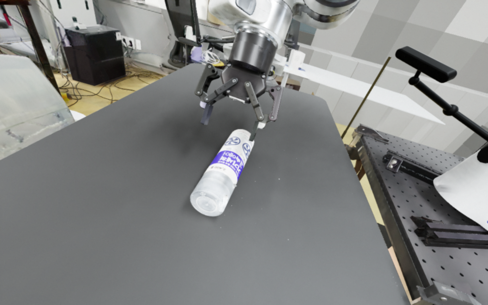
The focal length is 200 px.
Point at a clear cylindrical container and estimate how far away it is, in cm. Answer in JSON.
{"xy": [216, 182], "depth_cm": 32.0}
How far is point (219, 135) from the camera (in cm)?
53.8
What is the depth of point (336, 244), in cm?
34.7
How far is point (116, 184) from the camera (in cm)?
34.8
